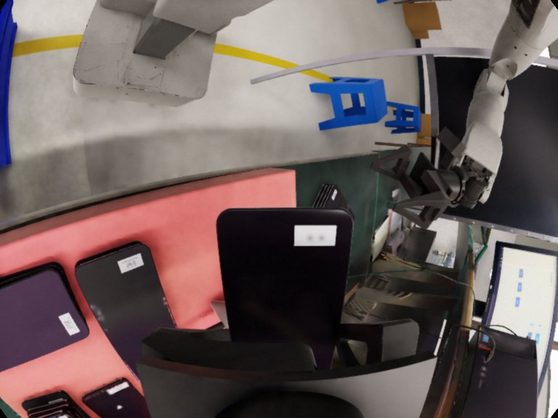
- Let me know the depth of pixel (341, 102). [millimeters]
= 1536
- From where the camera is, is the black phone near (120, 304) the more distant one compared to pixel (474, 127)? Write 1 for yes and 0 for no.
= 0
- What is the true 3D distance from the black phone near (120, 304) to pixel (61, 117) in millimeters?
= 898
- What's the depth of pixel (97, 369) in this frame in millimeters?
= 168
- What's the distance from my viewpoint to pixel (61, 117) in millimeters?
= 574
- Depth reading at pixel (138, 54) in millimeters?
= 558
